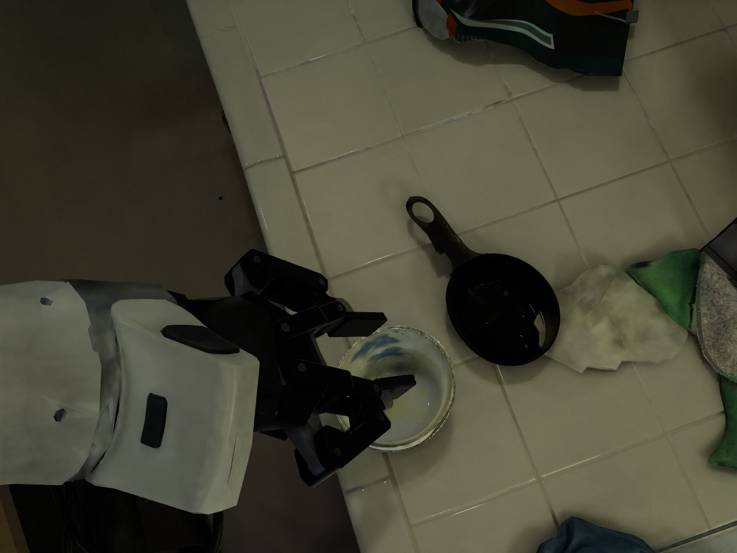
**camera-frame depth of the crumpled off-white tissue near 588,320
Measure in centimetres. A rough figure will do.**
Around 63 centimetres.

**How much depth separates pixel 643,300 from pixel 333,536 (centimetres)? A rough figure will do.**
Around 84 centimetres.

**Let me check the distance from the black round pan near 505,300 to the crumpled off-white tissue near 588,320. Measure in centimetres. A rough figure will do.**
Around 7 centimetres.

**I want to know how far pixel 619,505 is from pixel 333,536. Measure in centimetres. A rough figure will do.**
Around 97 centimetres.

